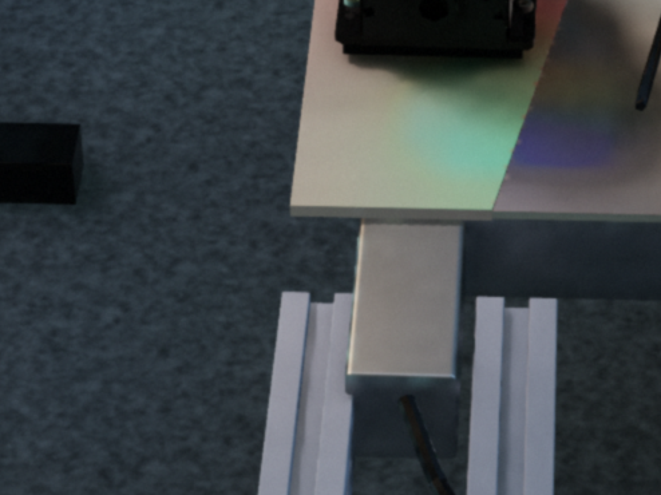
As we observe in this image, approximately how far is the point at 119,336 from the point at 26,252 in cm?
12.1

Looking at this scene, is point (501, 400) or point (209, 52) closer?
point (501, 400)

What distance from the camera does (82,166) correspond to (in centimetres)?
247.0

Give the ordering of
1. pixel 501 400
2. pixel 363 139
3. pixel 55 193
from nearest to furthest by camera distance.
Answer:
pixel 501 400
pixel 363 139
pixel 55 193

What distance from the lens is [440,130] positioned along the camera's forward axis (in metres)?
1.264

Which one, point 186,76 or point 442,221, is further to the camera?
point 186,76

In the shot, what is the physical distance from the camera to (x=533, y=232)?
1231mm

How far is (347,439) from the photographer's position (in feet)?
3.771

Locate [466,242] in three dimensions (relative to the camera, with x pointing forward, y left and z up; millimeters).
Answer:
(1236, -51, 2)

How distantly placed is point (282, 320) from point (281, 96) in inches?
53.00

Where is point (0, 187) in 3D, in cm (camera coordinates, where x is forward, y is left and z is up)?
(243.5, 24.5, 4.4)

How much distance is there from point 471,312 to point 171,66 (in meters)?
0.380

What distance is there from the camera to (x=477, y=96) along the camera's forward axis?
1280mm

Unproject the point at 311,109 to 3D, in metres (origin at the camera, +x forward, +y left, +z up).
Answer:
(1.277, 0.008, 0.054)

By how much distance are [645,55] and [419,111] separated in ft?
0.319

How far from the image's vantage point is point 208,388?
227.6cm

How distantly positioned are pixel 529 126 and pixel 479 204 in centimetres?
5.3

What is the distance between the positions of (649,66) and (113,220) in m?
1.202

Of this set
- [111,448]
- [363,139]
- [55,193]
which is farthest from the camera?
[55,193]

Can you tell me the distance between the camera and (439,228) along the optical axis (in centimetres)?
122.6

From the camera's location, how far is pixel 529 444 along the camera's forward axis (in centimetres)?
114.5

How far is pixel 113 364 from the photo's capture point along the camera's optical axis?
2.298 metres

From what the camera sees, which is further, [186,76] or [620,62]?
[186,76]
